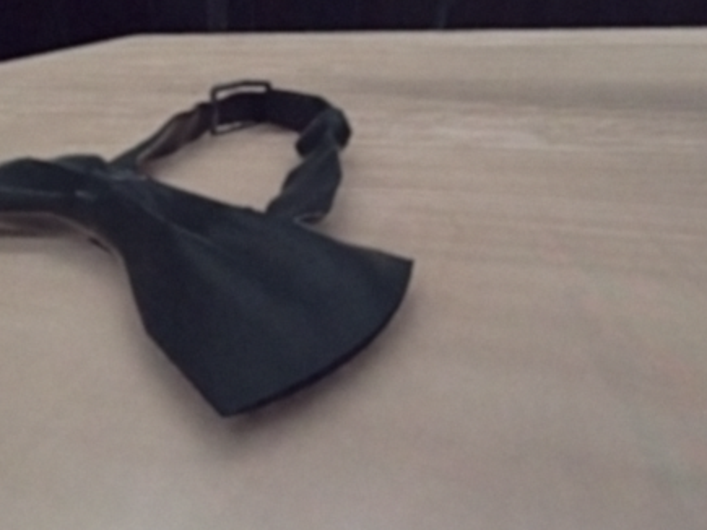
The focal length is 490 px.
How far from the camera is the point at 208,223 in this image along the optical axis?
0.072 meters

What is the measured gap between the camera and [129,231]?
70mm

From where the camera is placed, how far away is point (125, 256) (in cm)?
6.8

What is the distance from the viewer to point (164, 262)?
0.061 m

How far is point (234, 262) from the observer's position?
0.199ft

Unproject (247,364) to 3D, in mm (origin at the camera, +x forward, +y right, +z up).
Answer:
(50, -14, -11)

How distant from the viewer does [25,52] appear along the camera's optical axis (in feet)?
4.121

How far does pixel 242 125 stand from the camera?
160 millimetres

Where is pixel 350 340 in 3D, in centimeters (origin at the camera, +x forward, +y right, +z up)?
(5.8, -0.3, -0.9)

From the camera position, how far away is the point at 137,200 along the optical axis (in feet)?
0.233

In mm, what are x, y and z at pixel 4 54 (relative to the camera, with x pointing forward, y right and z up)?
(1225, -1107, 649)

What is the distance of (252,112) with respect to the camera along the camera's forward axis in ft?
0.533
